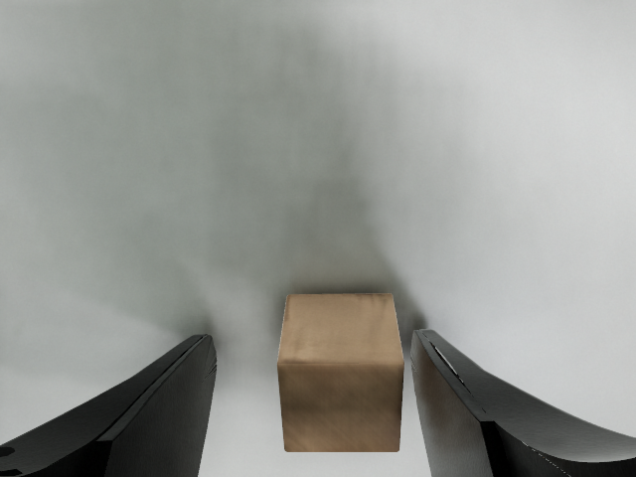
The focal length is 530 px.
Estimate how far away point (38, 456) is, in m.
0.076
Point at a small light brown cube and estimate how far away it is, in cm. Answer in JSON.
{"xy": [316, 355], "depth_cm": 12.4}
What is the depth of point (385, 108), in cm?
12.4
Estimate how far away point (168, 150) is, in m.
0.130
